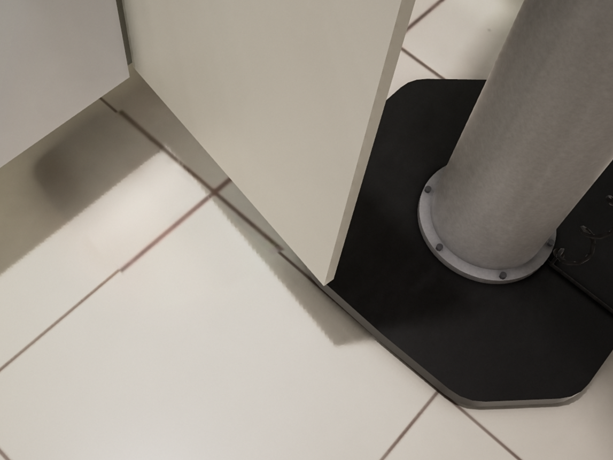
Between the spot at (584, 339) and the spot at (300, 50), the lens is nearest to the spot at (300, 50).
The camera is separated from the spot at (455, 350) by 102 cm.
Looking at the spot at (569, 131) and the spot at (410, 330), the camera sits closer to the spot at (569, 131).
